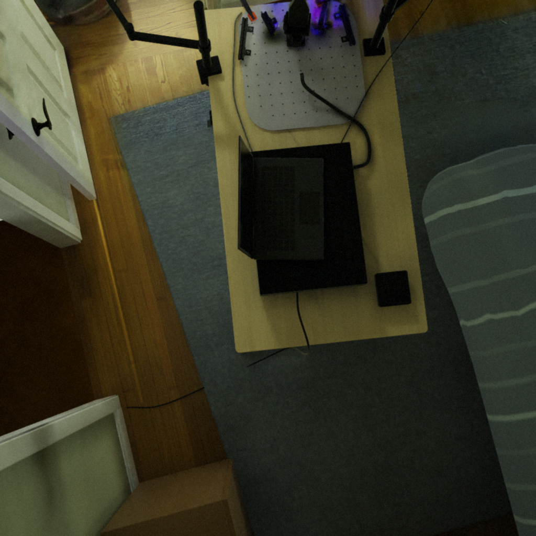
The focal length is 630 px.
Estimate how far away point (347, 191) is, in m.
2.10
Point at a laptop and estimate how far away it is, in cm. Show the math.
Location: (285, 185)
Opposite edges: (280, 259), (281, 158)
Size in the image = sqrt((281 - 280)^2 + (259 - 158)^2) = 101 px
Physical size: about 33.8 cm
Distance = focal length * physical size / size in the image = 630 * 33.8 / 101 = 210.8 cm
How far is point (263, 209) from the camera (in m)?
2.07
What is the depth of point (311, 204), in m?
2.08
